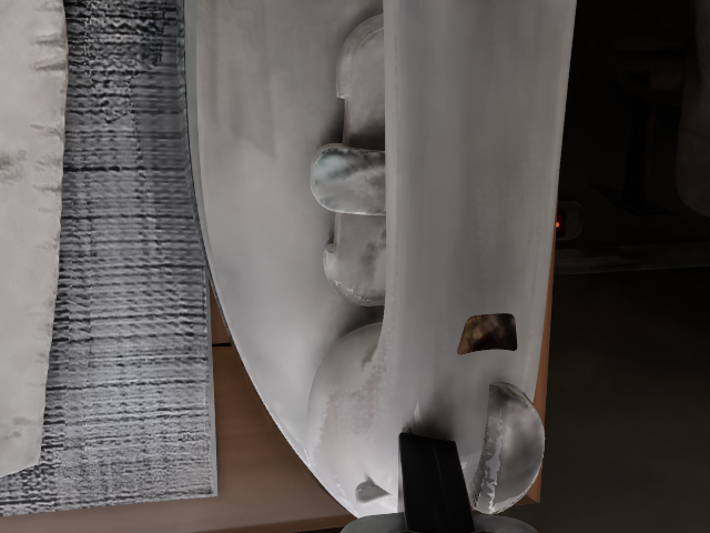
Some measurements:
Pixel (344,178) lies at roughly 20.4 cm from the camera.
Pixel (440,530) appears at a camera distance of 13.0 cm.
As far as I can tell, pixel (687,505) is 46.2 cm from the camera.
